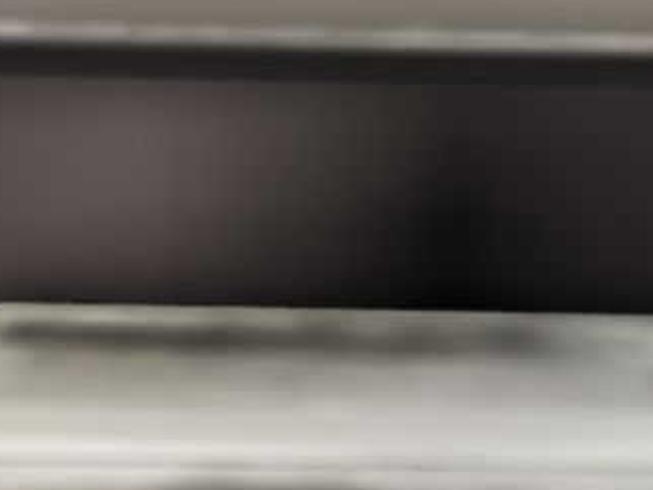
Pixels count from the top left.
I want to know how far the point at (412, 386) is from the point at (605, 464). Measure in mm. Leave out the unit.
14

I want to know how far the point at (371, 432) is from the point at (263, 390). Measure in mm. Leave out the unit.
9

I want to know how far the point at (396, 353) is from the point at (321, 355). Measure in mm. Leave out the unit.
5

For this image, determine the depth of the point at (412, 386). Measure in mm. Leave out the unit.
95

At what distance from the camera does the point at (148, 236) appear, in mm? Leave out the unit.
106

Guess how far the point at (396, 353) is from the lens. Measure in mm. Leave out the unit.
99

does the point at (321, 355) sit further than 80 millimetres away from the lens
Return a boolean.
True

